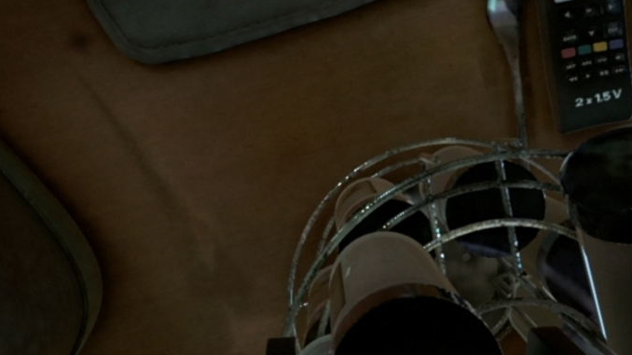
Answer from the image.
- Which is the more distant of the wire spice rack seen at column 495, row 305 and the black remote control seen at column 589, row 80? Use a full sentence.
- Comparing the wire spice rack seen at column 495, row 305 with the black remote control seen at column 589, row 80, the object at greater depth is the black remote control.
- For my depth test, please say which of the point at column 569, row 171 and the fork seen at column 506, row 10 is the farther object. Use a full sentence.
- In this photo, of the point at column 569, row 171 and the fork seen at column 506, row 10, the more distant one is the fork seen at column 506, row 10.
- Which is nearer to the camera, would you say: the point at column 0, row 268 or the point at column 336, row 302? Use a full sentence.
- Depth-wise, of the point at column 0, row 268 and the point at column 336, row 302, the nearer is the point at column 336, row 302.
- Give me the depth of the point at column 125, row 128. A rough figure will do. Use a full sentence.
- The point at column 125, row 128 sits 38 centimetres from the camera.
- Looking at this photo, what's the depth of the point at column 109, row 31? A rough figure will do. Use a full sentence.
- The point at column 109, row 31 sits 37 centimetres from the camera.
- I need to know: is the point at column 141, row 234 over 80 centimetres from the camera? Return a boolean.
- false
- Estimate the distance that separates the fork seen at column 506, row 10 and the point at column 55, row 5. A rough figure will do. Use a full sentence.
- The distance separating the fork seen at column 506, row 10 and the point at column 55, row 5 is roughly 26 centimetres.
